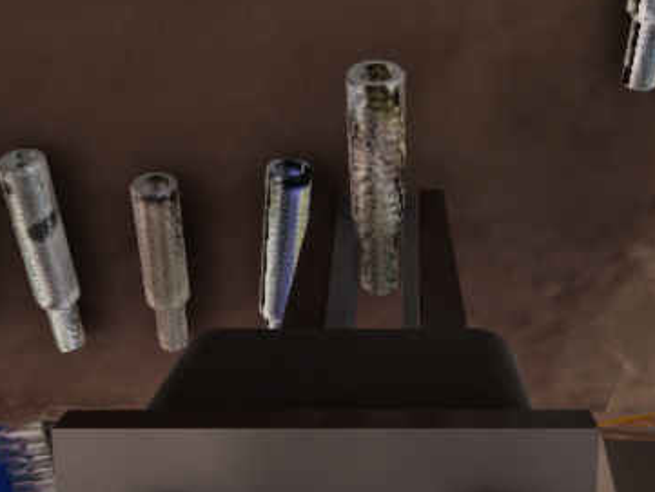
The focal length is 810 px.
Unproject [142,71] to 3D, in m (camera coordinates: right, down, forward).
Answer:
(-0.034, -0.033, 0.153)

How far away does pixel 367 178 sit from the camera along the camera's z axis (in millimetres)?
125

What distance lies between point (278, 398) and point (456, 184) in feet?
0.39

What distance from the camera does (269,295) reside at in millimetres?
174

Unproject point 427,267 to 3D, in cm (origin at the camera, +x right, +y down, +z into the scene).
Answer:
(1.5, 0.3, 12.2)

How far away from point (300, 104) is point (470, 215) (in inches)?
1.68

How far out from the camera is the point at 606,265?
17.2 cm

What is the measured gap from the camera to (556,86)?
0.481 ft

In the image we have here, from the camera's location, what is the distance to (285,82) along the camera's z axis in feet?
0.50

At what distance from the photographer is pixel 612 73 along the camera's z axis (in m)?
0.14

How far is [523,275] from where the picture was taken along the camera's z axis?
0.577 feet

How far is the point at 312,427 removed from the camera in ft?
0.14
